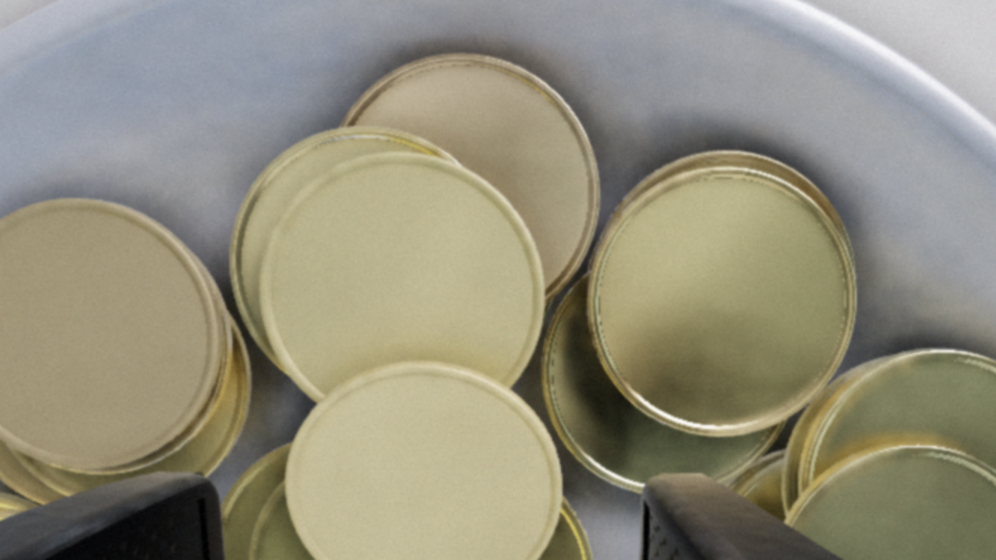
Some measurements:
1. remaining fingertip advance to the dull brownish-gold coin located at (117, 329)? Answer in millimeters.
22 millimetres
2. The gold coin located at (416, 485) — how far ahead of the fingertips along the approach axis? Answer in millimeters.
17 millimetres
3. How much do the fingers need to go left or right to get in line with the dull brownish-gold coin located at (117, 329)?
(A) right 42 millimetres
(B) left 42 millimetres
(B) left 42 millimetres
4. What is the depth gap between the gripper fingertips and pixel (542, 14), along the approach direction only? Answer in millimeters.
23 millimetres
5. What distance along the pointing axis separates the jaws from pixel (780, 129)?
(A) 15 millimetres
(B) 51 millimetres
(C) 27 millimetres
(C) 27 millimetres
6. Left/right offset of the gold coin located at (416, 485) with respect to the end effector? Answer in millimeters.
Left 5 millimetres
